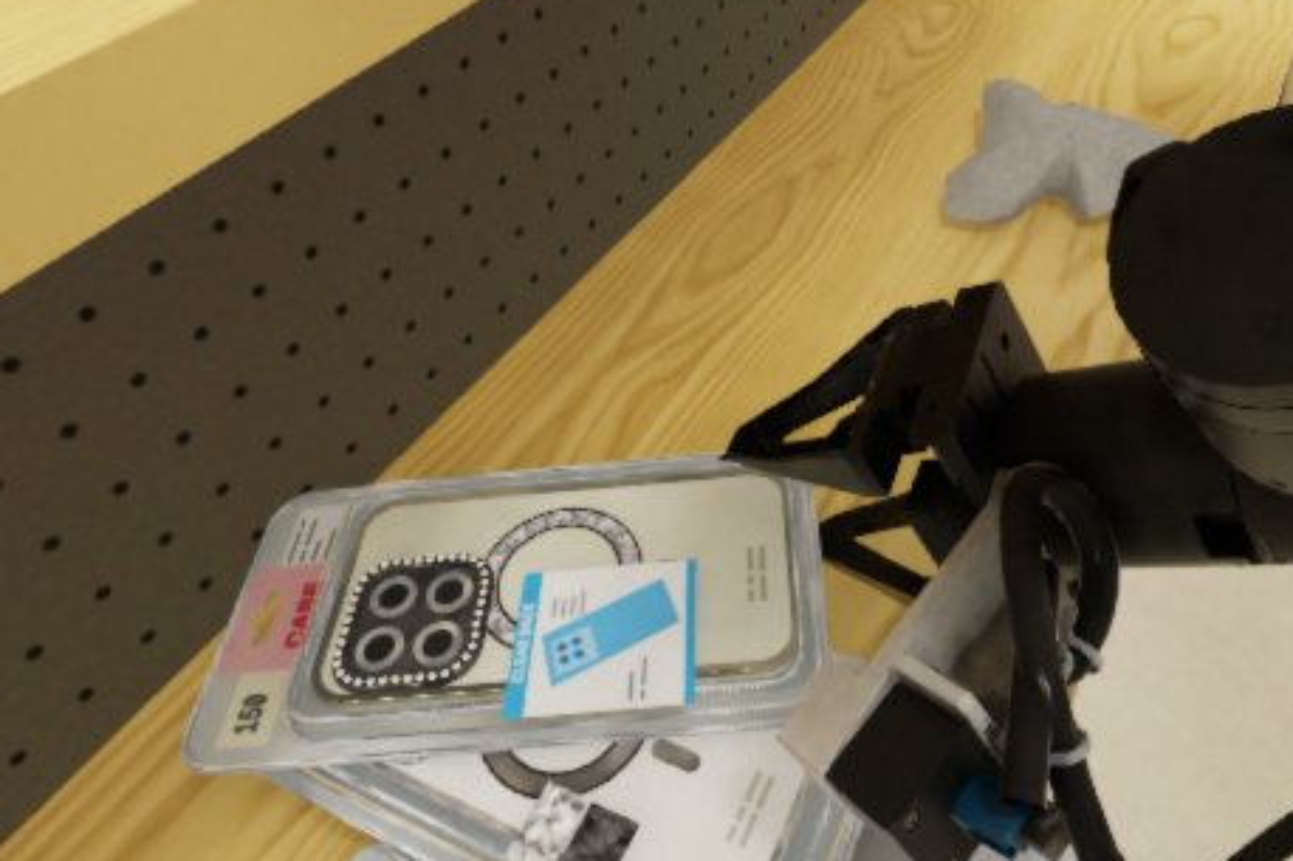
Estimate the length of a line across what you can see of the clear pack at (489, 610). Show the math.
Real span ≈ 20.5 cm
Opposite edges: (223, 633), (824, 583)
Span in the image = √((824 - 223)² + (633 - 583)²) = 603 px
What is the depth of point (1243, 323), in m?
0.161
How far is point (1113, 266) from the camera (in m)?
0.181
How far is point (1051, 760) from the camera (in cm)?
20.6
